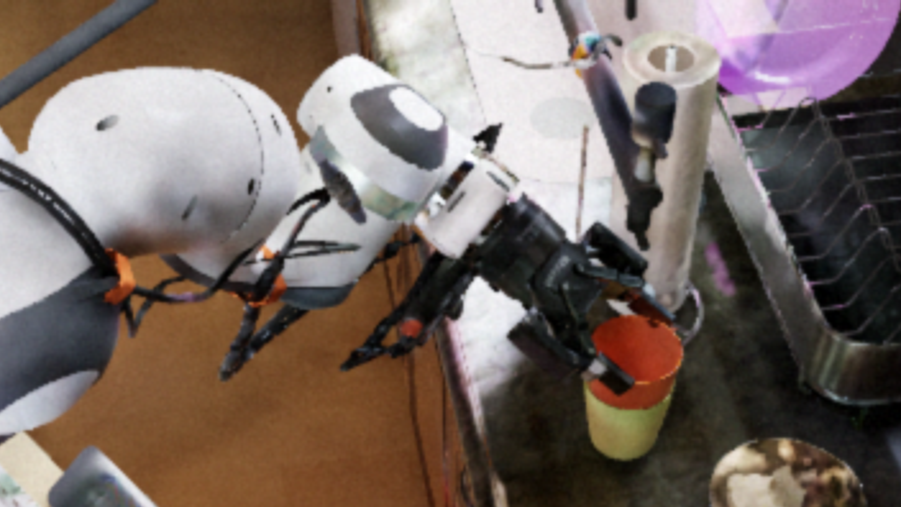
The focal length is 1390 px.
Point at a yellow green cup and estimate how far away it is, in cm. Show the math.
Location: (630, 431)
Endpoints: (589, 421), (662, 419)
Apparent size = √((662 − 589)² + (421 − 419)²) = 73 px
Physical size ≈ 6.2 cm
Depth = focal length × physical size / apparent size = 1390 × 6.2 / 73 = 118.1 cm
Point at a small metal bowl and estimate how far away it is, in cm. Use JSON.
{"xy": [828, 474], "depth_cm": 113.9}
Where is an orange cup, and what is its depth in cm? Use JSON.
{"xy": [638, 341], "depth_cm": 118.8}
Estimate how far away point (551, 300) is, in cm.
111.9
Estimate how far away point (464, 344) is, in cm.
132.4
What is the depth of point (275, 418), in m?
2.472
